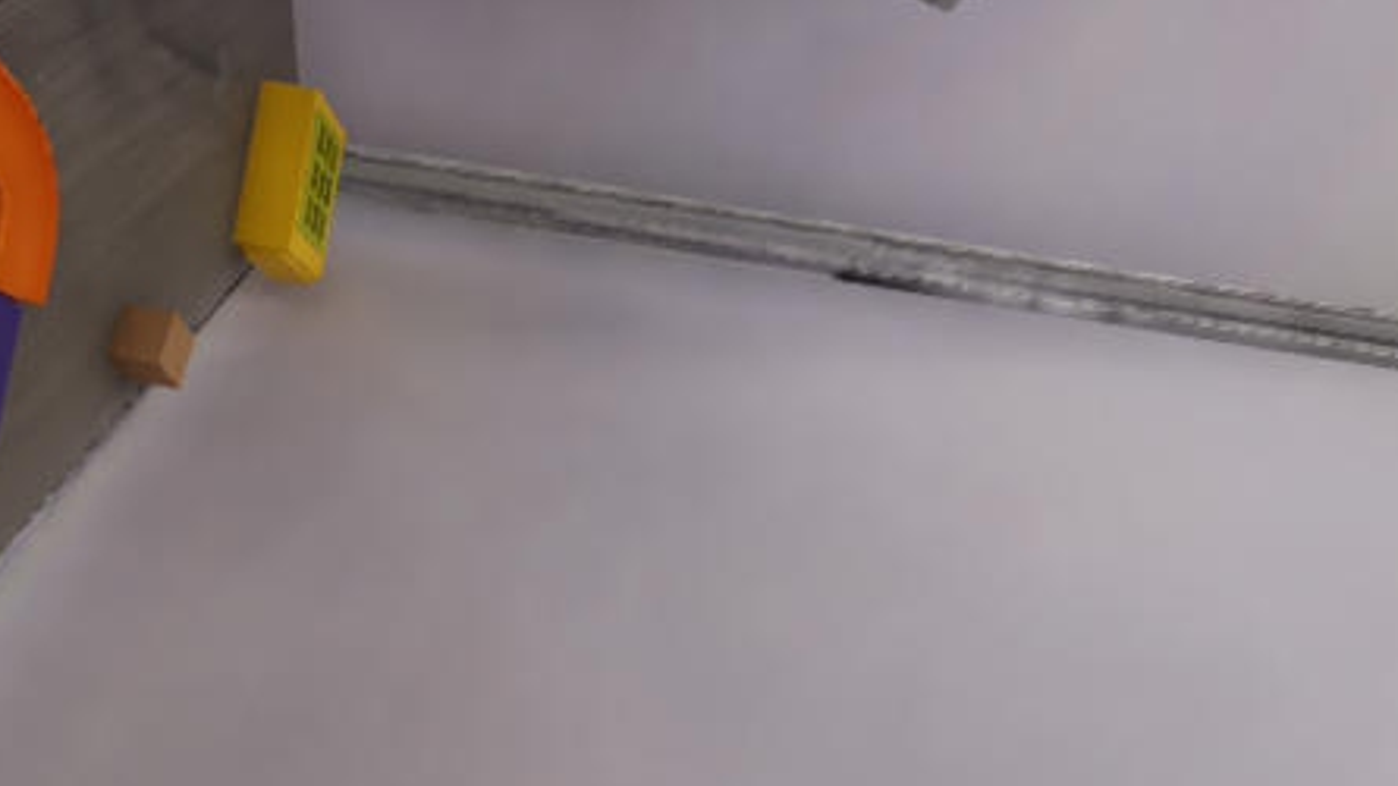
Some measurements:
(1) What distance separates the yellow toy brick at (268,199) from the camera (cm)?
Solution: 59.4 cm.
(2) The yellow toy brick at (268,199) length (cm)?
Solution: 11.3 cm.
